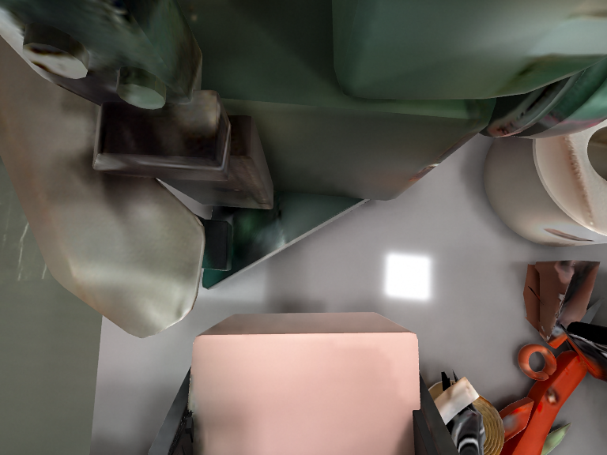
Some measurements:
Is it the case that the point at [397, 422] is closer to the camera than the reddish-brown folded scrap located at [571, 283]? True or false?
true
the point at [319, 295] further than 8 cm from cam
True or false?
true
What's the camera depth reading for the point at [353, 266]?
about 20.8 cm
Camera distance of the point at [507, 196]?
about 19.5 cm
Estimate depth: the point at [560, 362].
about 19.0 cm
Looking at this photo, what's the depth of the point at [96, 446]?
about 19.1 cm
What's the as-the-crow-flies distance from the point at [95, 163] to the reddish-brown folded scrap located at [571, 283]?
about 25.1 cm
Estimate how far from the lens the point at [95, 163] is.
about 8.5 cm
